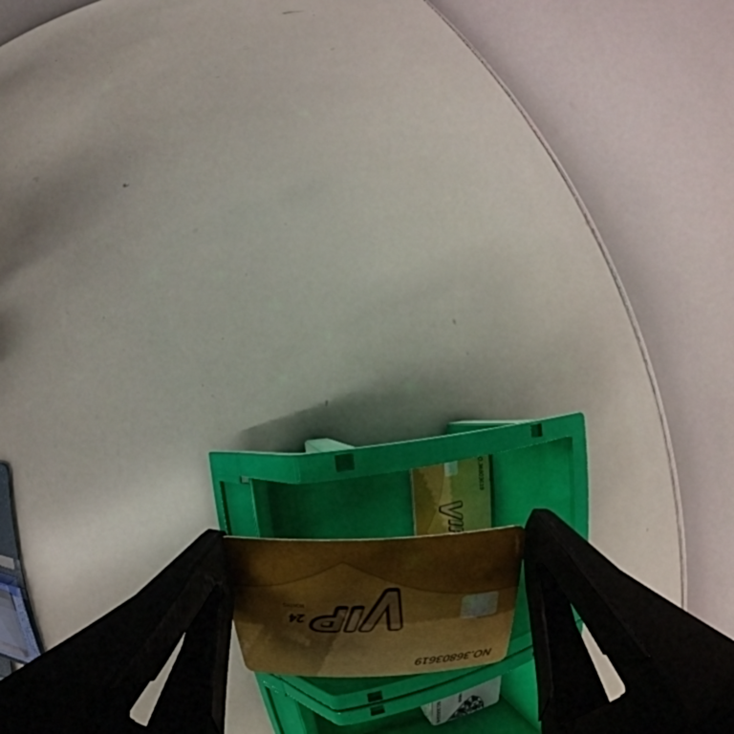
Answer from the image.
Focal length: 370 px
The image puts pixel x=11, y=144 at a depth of 168 mm.
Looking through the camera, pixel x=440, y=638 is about 91 mm away.
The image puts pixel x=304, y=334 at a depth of 215 mm.
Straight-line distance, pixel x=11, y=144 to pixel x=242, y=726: 484 mm.
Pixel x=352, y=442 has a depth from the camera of 214 mm.
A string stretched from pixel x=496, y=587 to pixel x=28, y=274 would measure 301 mm.
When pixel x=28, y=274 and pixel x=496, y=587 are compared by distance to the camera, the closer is pixel x=496, y=587.
